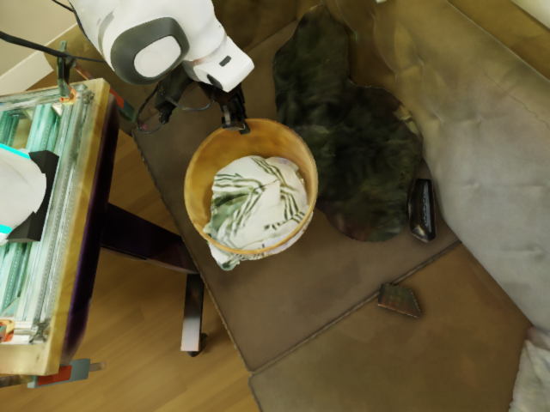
(1) From the camera, how far is the round orange-tan container at (197, 190)?
Solution: Roughly 30.7 inches.
(2) How far into the scene is the dark blanket at (367, 170), counting from the camera?
Solution: Roughly 33.4 inches.
(3) Between the round orange-tan container at (197, 190) and the small dark flat block at (401, 296), how far is it?
Solution: Roughly 19.6 inches.
(4) distance the dark elongated block at (423, 214) and the dark blanket at (367, 170)
Solution: Roughly 6.5 inches.
(5) For this image, is the small dark flat block at (401, 296) less than 57 inches away from the camera? Yes or no?
Solution: Yes.
(6) How far is the dark elongated block at (423, 214) from where the picture was taken?
Solution: Roughly 30.2 inches.
